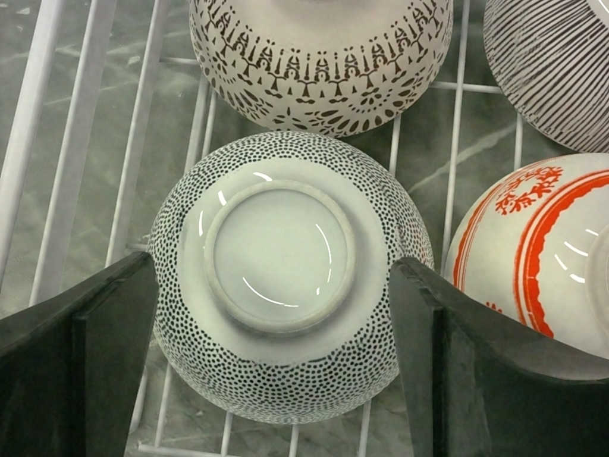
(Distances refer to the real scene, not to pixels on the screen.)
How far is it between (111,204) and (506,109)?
0.208m

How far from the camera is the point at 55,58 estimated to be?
30.3cm

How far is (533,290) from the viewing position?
0.187 metres

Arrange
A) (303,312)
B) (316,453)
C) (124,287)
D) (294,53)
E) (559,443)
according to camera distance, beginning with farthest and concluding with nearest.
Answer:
(316,453) > (294,53) > (303,312) > (124,287) > (559,443)

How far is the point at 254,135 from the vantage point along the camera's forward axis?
0.214m

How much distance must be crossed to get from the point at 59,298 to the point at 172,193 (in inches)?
4.07

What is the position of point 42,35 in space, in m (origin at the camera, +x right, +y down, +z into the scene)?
(-0.068, -0.050, 0.147)

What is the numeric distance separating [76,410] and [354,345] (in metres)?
0.097

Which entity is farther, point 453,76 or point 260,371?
point 453,76

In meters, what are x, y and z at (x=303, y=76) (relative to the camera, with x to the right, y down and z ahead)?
(-0.001, -0.056, 0.211)

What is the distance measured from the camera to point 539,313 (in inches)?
7.29

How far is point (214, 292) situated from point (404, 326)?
0.214 feet

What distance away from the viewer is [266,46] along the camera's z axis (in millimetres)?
208

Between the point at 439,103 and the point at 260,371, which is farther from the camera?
the point at 439,103

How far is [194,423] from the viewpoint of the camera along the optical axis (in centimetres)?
26.8

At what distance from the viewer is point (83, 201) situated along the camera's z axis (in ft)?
0.947

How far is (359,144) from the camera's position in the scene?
29.1cm
